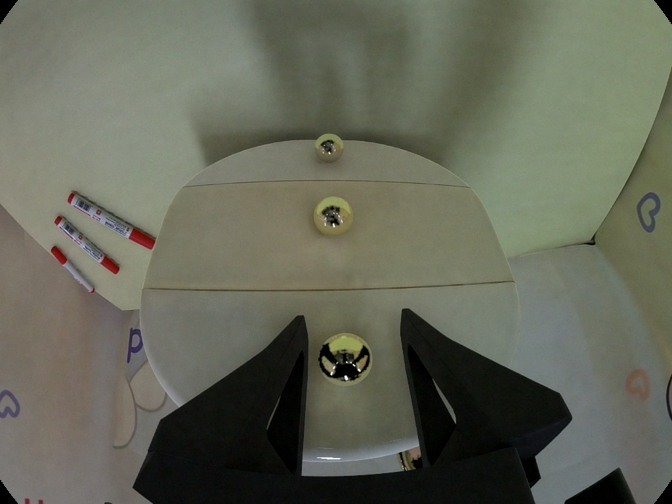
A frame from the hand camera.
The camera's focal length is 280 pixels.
The horizontal and vertical correction to target pixel [287, 117] is 4.8 centimeters to the left and 8.1 centimeters up.
Along where the gripper points, the separation between its tips and the red capped marker at [81, 240] is 17.9 centimeters.
To bring the tool in line with the red capped marker at [81, 240], nudge it left.
To be aimed dead at pixel [541, 146], I should move in my camera view up.
To land the fingertips on pixel [129, 199], translate the gripper 25.0 centimeters to the left, 1.4 centimeters up and 17.4 centimeters forward.
The forward offset of pixel [541, 146] from the gripper's fingertips along the tool axis is 17.2 centimeters.
Compared with the jaws, pixel [541, 146] is off to the right.
Along the gripper's pointing direction, pixel [287, 117] lies ahead of the fingertips by 15.3 centimeters.
